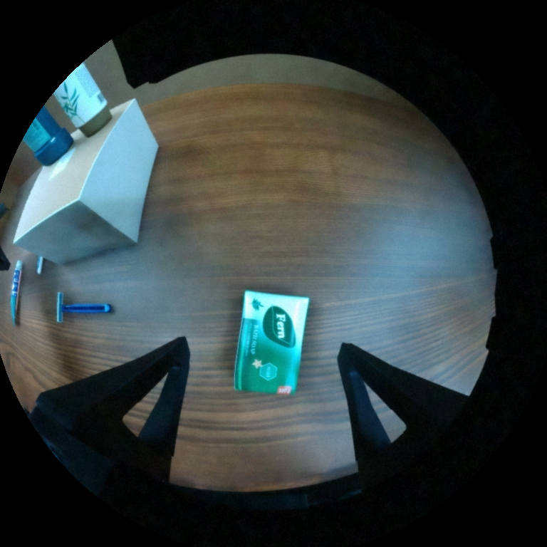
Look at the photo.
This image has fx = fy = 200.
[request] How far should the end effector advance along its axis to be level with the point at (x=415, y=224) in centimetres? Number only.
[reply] 15.8
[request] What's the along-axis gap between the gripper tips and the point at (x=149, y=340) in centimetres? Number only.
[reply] 6.0
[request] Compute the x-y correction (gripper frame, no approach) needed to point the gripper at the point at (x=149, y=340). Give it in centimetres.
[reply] 12.7 to the left and 5.5 down
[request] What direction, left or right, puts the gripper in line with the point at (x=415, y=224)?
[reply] right
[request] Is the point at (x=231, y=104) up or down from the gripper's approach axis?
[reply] up
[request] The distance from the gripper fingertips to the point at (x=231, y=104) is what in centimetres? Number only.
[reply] 41.9
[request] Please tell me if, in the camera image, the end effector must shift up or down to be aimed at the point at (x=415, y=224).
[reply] up
